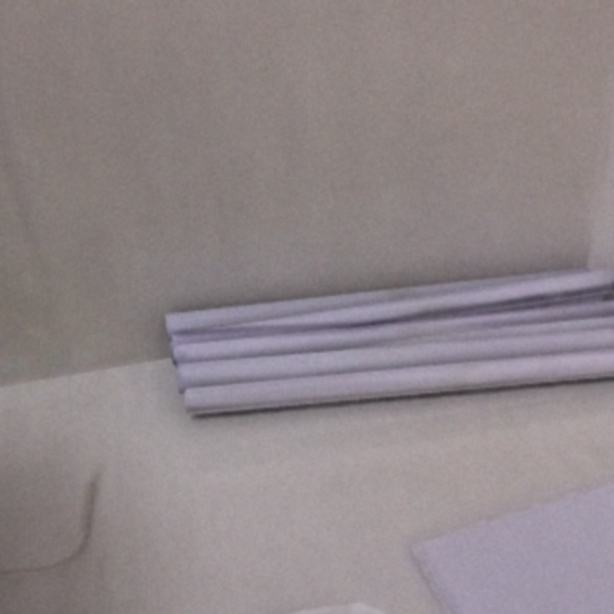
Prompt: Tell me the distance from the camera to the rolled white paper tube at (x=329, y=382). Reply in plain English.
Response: Depth: 36.0cm.

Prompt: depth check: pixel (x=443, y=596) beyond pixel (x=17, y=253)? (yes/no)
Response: no

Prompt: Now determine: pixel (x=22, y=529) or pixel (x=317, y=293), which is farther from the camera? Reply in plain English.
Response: Pixel (x=317, y=293) is further away.

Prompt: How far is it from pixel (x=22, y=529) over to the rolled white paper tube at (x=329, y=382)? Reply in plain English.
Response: roughly 13.9cm

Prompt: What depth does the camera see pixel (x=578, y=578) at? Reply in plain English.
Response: 27.8cm or so.

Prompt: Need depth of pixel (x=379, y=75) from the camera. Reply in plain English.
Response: Its depth is about 35.2cm.

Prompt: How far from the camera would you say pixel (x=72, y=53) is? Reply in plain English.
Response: 32.3cm or so.

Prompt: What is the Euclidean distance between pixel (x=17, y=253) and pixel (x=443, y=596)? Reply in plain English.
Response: roughly 22.5cm

